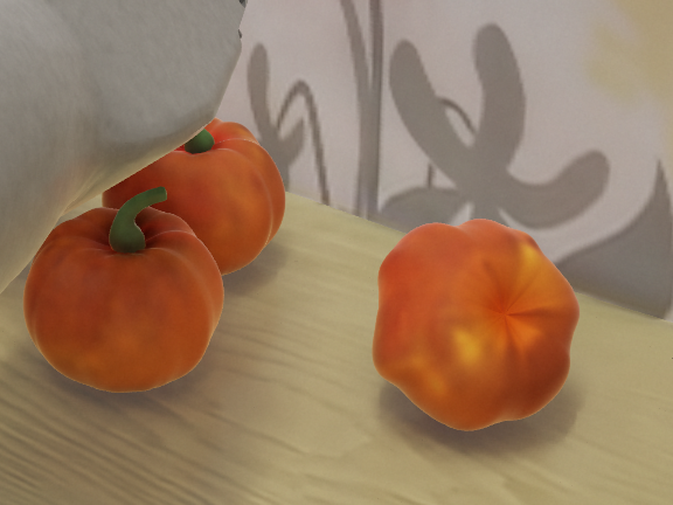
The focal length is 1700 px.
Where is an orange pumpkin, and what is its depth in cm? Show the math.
Pixel: (117, 319)
Edge pixels: (32, 340), (213, 258)
Size in pixels = sqrt((213 - 32)**2 + (340 - 258)**2) = 199 px
Actual size ~ 8.1 cm
Depth = focal length * actual size / size in pixels = 1700 * 8.1 / 199 = 69.2 cm
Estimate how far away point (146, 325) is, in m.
0.67
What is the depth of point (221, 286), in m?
0.70
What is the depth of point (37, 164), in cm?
43.9
